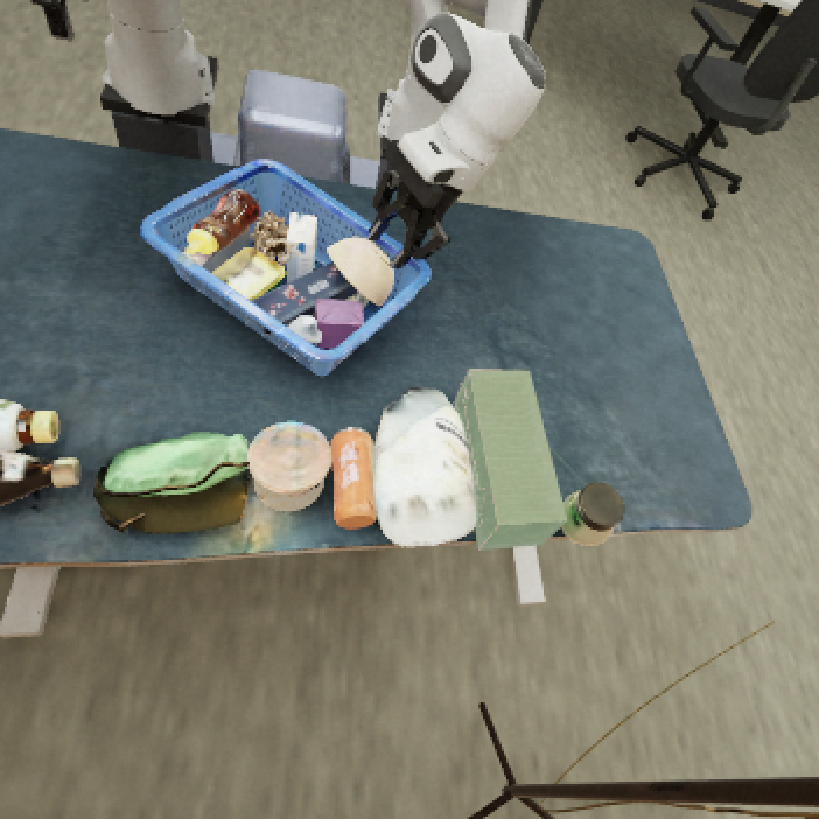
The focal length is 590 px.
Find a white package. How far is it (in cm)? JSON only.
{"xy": [414, 463], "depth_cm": 81.0}
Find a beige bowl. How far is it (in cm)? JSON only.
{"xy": [346, 257], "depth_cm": 85.9}
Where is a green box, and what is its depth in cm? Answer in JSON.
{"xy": [516, 444], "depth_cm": 81.1}
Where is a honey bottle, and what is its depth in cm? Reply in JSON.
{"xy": [225, 220], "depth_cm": 85.0}
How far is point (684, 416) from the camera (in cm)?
106.8
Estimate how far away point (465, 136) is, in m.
0.741
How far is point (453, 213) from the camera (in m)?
1.186
